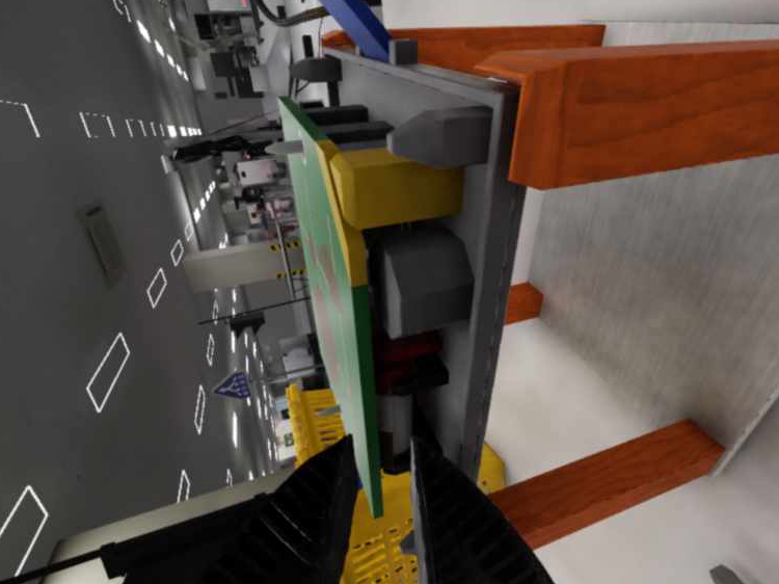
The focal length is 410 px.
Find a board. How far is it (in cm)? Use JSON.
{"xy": [339, 243], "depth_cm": 9.7}
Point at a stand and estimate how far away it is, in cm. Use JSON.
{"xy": [651, 185], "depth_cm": 18.5}
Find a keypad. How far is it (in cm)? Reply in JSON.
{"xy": [452, 282], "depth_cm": 9.3}
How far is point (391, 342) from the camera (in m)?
0.12
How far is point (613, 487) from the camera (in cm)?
16.4
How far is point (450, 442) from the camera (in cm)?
13.5
